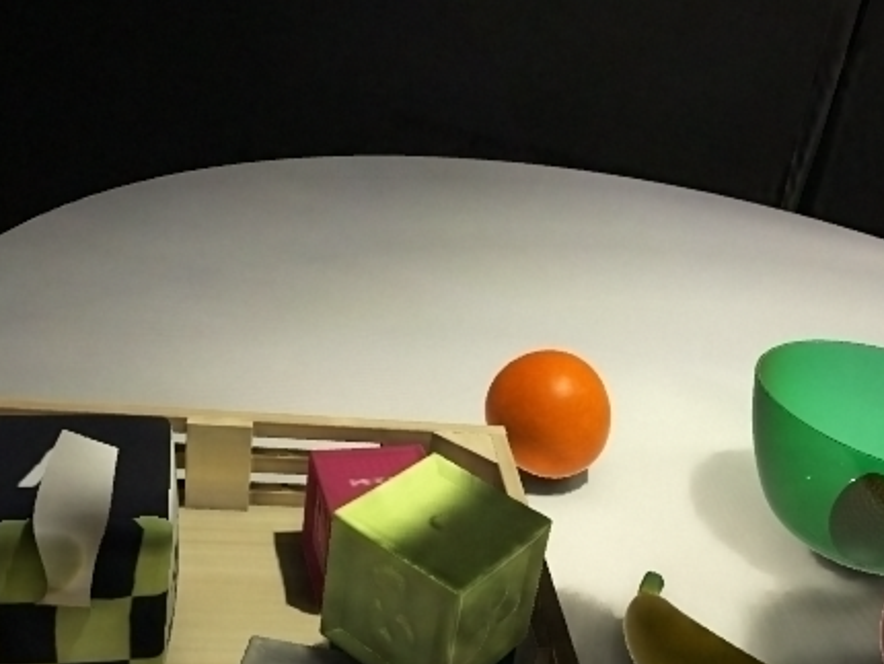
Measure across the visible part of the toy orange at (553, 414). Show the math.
Actual size ≈ 7.1 cm
Opposite edges: (514, 359), (589, 465)
Size in the image = sqrt((589 - 514)^2 + (465 - 359)^2) = 130 px
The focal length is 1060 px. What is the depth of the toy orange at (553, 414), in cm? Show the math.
Distance = focal length * actual size / size in the image = 1060 * 7.1 / 130 = 57.9 cm
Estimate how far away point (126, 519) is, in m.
0.377
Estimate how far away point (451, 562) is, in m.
0.339
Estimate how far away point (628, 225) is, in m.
1.057
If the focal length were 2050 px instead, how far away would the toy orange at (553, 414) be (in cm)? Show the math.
Distance = focal length * actual size / size in the image = 2050 * 7.1 / 130 = 112.0 cm
